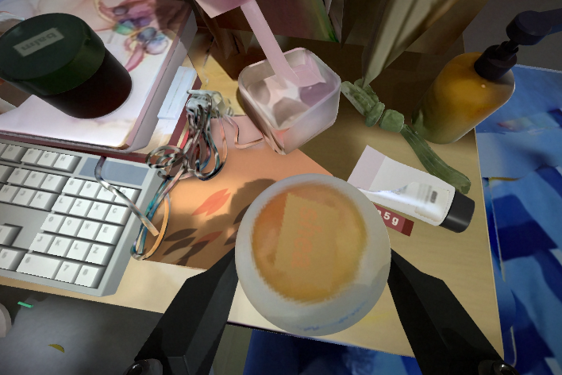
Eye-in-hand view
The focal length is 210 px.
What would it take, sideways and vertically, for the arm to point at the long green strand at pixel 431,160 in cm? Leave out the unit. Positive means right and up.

14.6, 0.7

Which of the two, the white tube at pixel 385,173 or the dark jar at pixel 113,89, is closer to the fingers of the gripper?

white tube

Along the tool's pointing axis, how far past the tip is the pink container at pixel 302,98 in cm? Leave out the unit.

16.5

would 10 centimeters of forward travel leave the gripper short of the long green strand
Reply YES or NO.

YES

